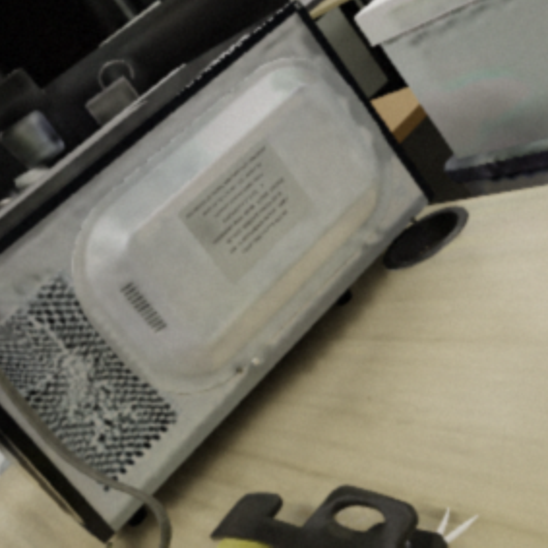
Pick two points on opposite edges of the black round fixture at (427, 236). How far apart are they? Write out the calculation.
Real span ≈ 9.5 cm
Edges: (383, 266), (466, 210)
Span in the image = √((466 - 383)² + (266 - 210)²) = 100 px
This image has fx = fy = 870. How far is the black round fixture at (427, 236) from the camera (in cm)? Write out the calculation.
Depth = focal length × real span / span in the image = 870 × 9.5 / 100 = 82.7 cm
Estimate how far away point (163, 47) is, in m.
1.591
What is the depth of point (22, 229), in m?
0.673
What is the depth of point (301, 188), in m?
0.751
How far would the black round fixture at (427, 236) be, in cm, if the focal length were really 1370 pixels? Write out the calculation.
Depth = focal length × real span / span in the image = 1370 × 9.5 / 100 = 130.2 cm
